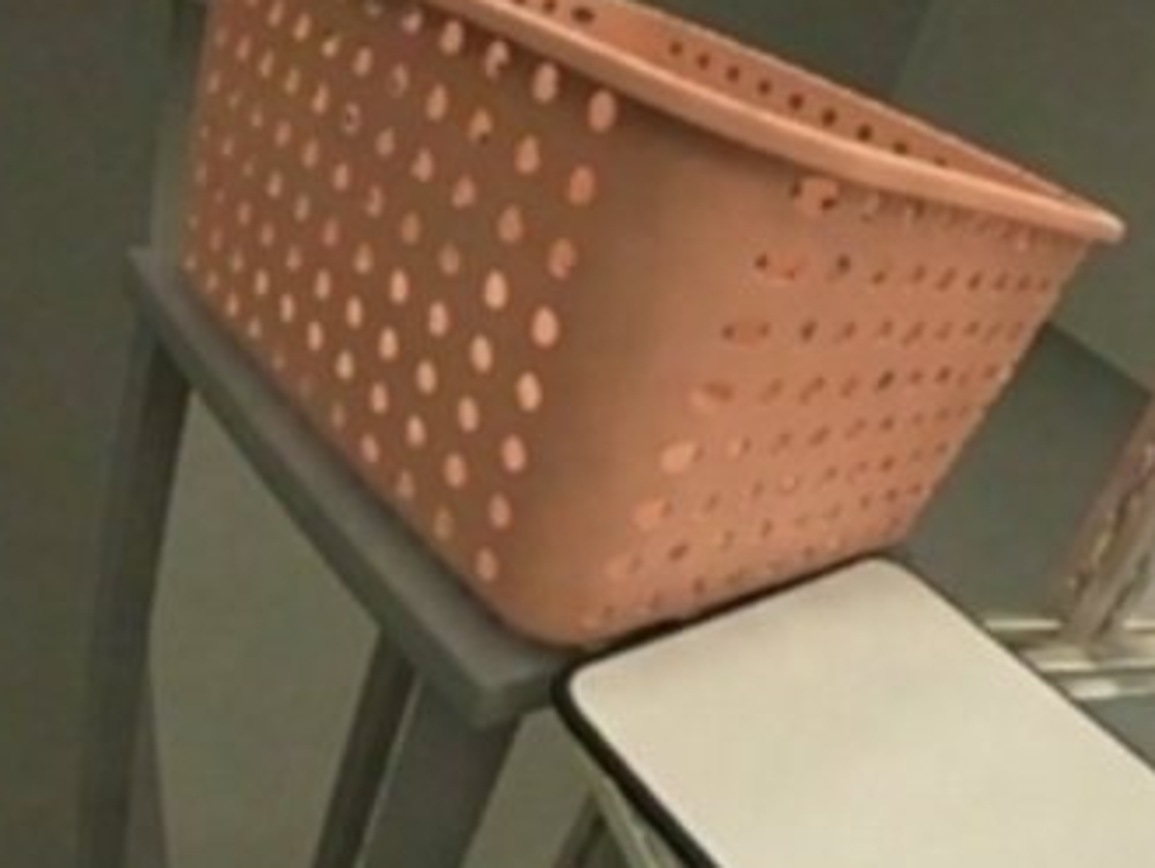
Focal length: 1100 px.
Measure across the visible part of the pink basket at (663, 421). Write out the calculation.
True span ≈ 33.4 cm
Edges: (189, 150), (944, 473)
Span in pixels = √((944 - 189)² + (473 - 150)²) = 821 px
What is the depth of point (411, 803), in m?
0.34
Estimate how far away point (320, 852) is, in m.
0.79
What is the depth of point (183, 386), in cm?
48.6
